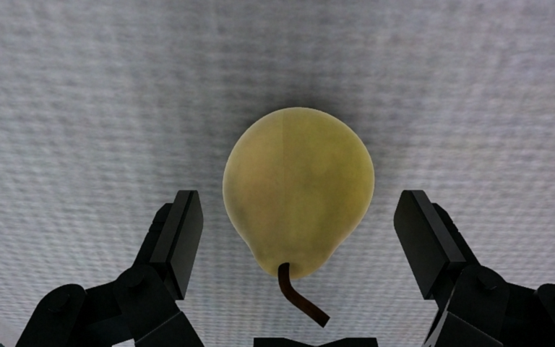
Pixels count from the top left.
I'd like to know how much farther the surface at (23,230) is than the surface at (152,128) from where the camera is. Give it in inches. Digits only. 2.1
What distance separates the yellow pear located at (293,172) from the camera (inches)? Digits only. 4.4
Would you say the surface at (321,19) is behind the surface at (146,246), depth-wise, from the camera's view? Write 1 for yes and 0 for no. 1
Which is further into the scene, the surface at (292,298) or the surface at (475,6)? surface at (475,6)
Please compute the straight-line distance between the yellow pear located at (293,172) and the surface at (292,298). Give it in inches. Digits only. 1.7
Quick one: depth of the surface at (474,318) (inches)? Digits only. 3.0
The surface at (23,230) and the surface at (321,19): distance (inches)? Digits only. 9.9
